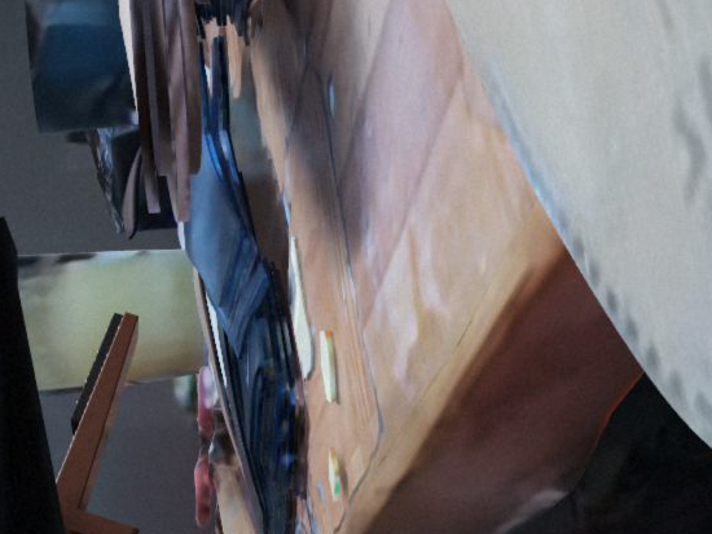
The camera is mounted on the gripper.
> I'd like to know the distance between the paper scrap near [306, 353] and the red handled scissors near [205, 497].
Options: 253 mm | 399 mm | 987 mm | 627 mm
399 mm
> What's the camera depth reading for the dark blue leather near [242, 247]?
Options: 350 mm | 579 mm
579 mm
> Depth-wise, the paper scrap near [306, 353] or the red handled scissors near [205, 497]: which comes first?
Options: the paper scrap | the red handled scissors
the paper scrap
